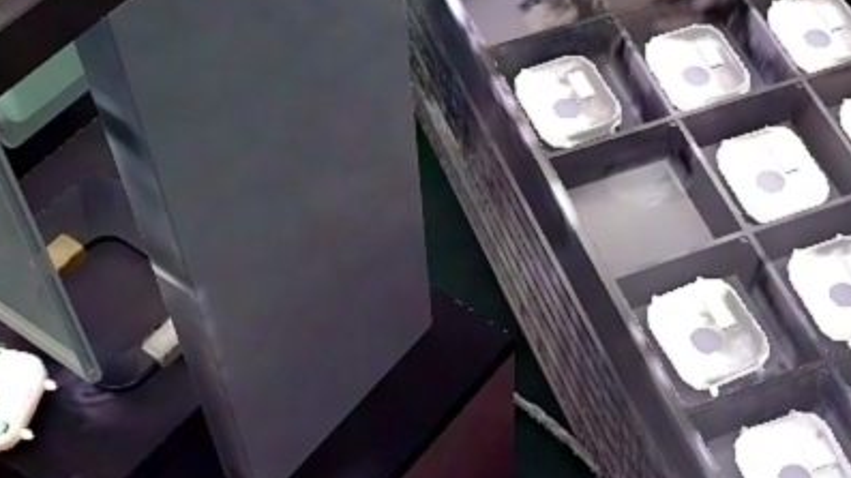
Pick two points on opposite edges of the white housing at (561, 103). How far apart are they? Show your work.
Physical size ~ 4.0 cm
Edges: (527, 114), (608, 88)
Size in the image = sqrt((608 - 527)**2 + (114 - 88)**2) = 85 px
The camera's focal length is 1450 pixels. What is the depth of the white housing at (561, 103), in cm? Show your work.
Depth = focal length * physical size / size in the image = 1450 * 4.0 / 85 = 68.2 cm
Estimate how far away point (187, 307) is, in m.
0.421
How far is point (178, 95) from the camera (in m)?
0.358
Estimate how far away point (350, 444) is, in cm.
53.5
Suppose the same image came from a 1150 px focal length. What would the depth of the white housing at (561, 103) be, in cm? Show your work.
Depth = focal length * physical size / size in the image = 1150 * 4.0 / 85 = 54.1 cm
